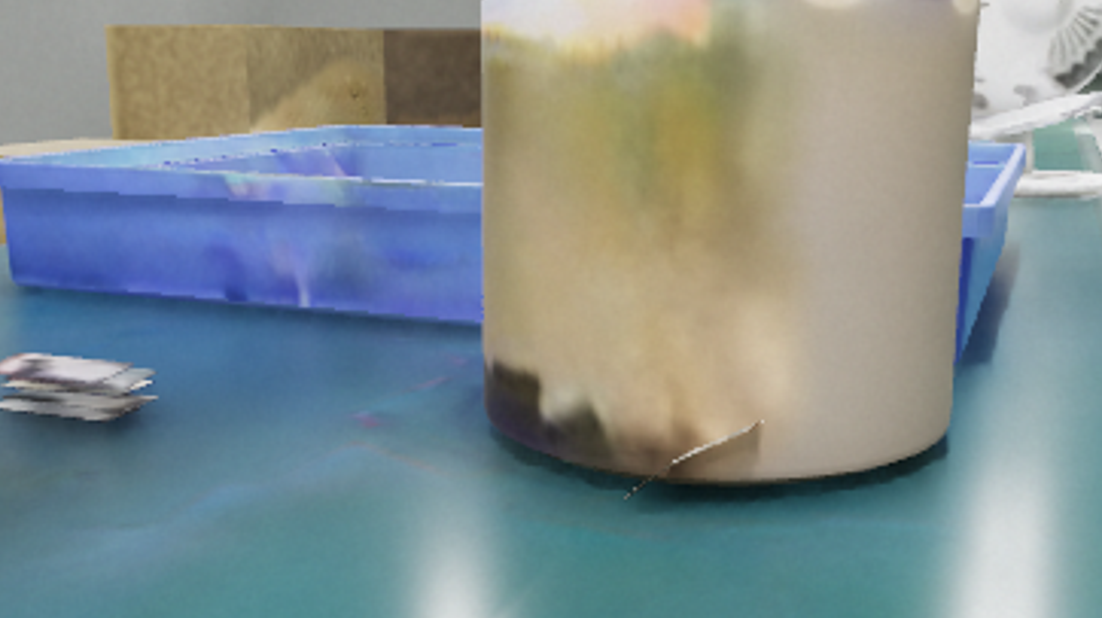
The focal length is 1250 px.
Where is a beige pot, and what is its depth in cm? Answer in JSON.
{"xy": [738, 193], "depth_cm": 22.6}
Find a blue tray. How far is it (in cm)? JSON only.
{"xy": [74, 223], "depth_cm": 42.8}
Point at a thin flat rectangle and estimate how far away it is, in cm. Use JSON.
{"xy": [56, 366], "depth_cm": 28.6}
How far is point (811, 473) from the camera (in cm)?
23.8
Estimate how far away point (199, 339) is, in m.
0.366
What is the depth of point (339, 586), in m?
0.198
